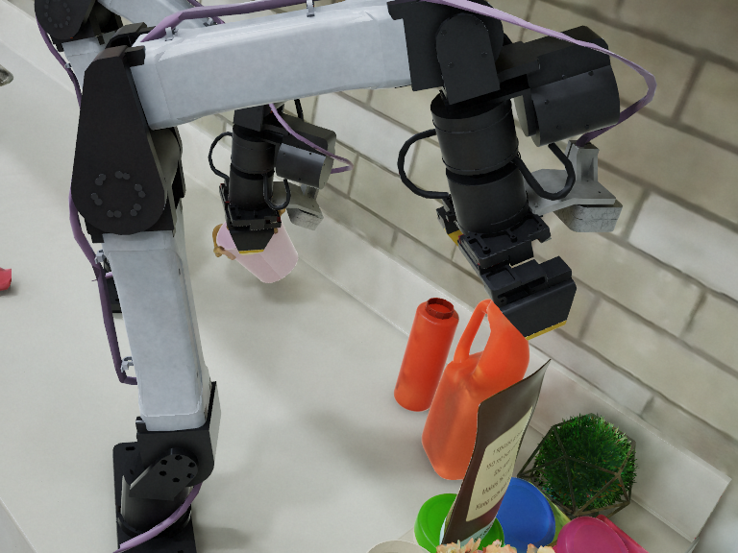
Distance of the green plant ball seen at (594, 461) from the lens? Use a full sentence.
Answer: The camera is separated from the green plant ball seen at (594, 461) by 33.9 in.
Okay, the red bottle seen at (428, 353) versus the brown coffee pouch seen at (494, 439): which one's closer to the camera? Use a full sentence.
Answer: Weighing the red bottle seen at (428, 353) against the brown coffee pouch seen at (494, 439) for camera distance, the nearer is the brown coffee pouch.
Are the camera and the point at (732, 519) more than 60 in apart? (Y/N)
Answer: N.
